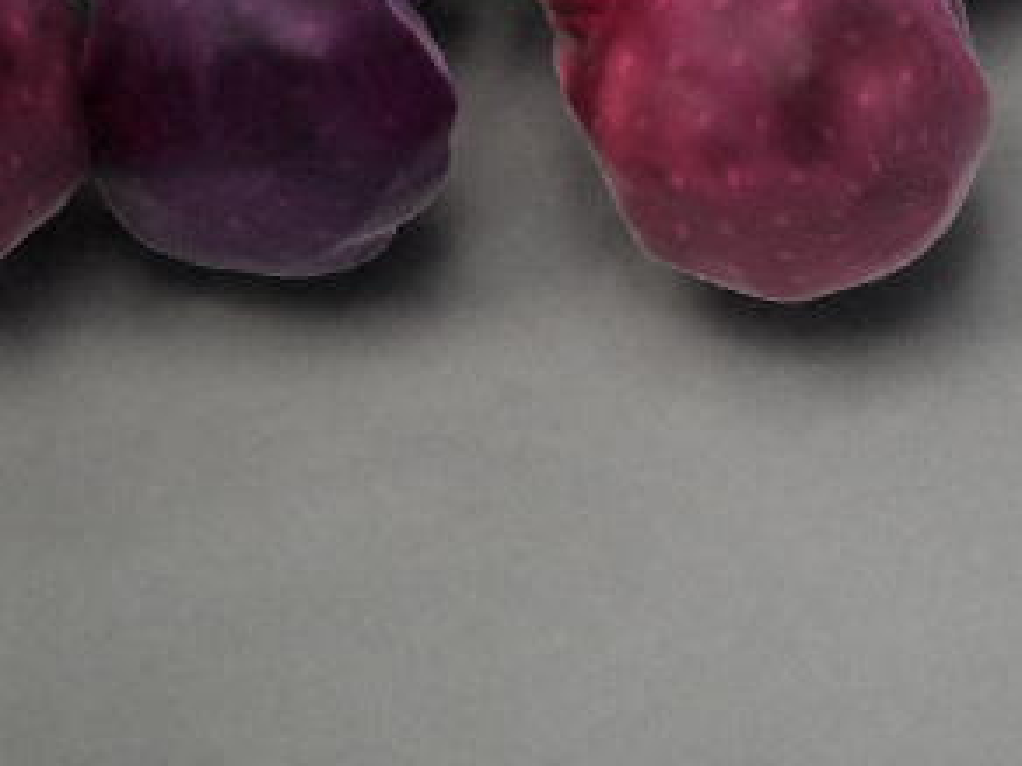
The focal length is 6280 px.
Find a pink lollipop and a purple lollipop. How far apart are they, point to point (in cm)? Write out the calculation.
Pink lollipop: pixel (740, 78), depth ≈ 40.9 cm
Purple lollipop: pixel (281, 29), depth ≈ 40.9 cm
Difference in the image plane ≈ 3.0 cm
Depth difference = 40.9 − 40.9 = 0.0 cm
Total distance = √(difference in the image plane² + depth difference²) = √(3.0² + 0.0²) = 3.0 cm
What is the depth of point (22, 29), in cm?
41.2
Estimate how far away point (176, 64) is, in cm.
41.1
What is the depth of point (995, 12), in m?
0.448
